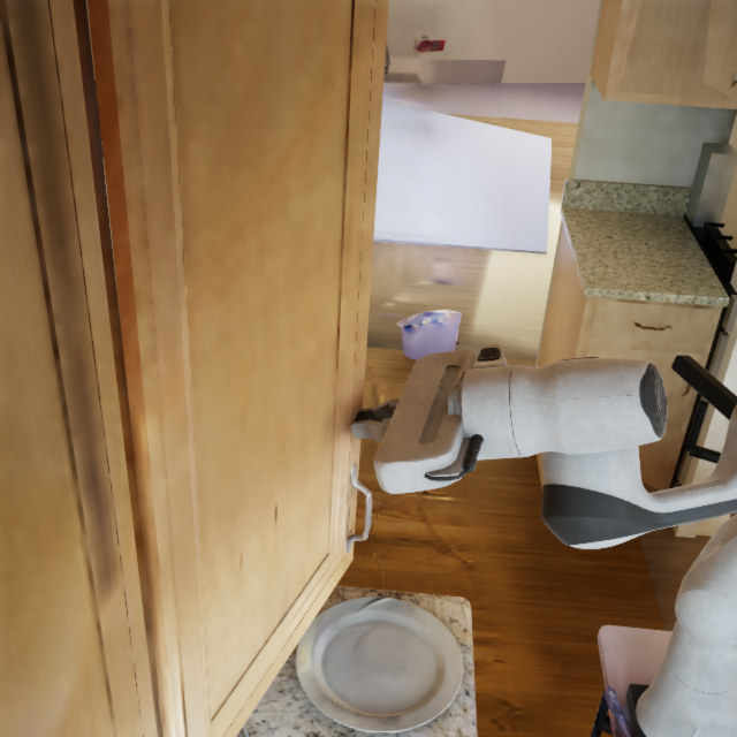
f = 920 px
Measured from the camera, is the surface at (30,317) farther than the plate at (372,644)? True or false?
False
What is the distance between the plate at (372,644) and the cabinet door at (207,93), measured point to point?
123 cm
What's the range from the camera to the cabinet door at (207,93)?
55 cm
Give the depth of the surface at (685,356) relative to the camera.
162 cm
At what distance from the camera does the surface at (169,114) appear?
51 cm
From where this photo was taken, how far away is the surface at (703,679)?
138 cm
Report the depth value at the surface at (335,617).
163 cm
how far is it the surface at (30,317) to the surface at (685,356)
141 cm
